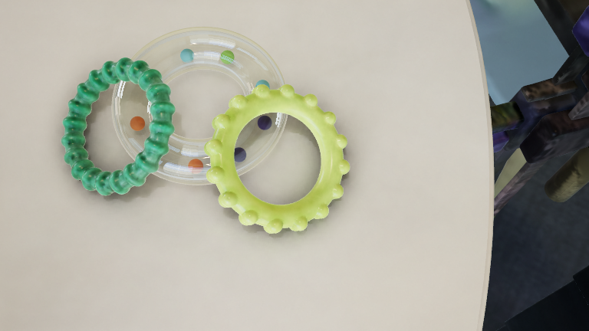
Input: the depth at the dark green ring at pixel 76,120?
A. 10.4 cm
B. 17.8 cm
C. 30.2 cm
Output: C
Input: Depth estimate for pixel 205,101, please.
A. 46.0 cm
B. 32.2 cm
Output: B
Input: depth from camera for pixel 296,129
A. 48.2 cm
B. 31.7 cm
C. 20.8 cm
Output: B
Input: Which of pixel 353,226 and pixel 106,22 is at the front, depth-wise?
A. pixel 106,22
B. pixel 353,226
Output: B
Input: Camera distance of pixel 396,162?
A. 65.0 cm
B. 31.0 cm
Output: B
